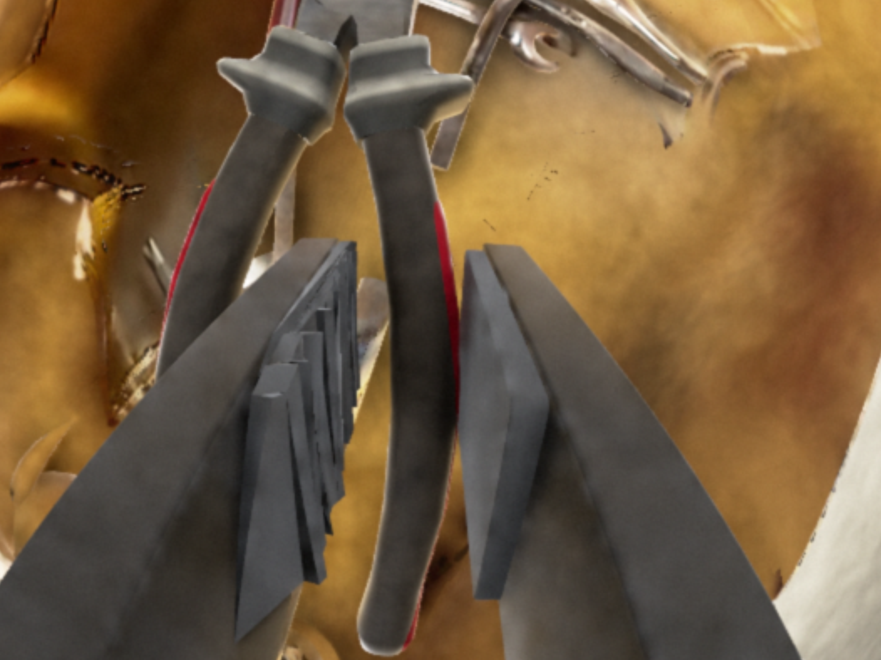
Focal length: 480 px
- how far forward must the claw go to be level with the open-ended spanner seen at column 525, row 44
(A) 100 mm
(B) 177 mm
- A
- gripper cam: up or down to line up with the bent metal bar?
(A) down
(B) up
- B
- Along the approach direction, how far must the gripper still advance to reach the bent metal bar?
(A) 47 mm
(B) 23 mm
(C) 95 mm
- C
- vertical distance from gripper axis to the open-ended spanner seen at column 525, row 44 (tool frame)?
(A) 65 mm down
(B) 65 mm up
- B
